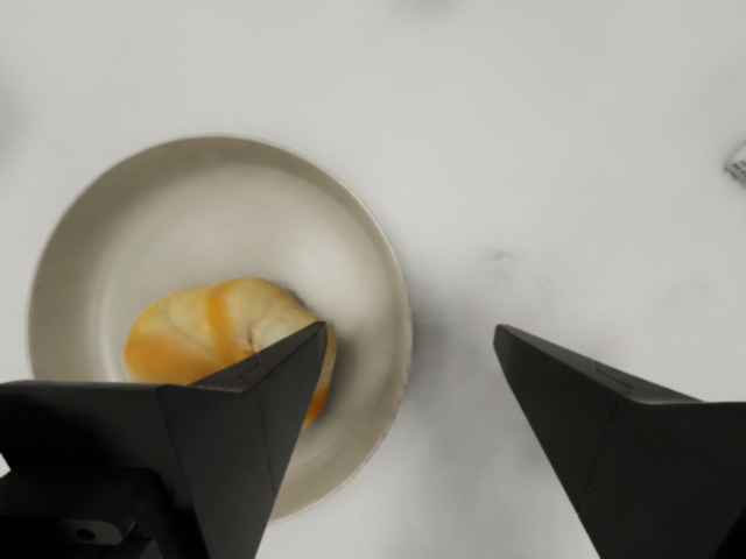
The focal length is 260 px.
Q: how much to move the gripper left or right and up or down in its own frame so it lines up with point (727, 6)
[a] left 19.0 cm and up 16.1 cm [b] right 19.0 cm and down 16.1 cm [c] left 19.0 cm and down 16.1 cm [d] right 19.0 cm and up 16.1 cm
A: [d] right 19.0 cm and up 16.1 cm
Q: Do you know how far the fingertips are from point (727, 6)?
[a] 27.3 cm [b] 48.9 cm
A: [a] 27.3 cm
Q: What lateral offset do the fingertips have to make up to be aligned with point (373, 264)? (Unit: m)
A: left 0.017 m
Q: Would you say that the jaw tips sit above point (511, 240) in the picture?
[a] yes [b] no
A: [b] no
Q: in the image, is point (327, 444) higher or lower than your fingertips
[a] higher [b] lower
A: [b] lower
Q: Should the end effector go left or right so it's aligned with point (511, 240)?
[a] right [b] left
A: [a] right
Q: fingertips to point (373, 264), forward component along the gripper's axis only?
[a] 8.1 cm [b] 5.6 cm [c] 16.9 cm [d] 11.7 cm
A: [b] 5.6 cm
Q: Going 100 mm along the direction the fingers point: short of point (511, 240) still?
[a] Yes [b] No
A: [b] No
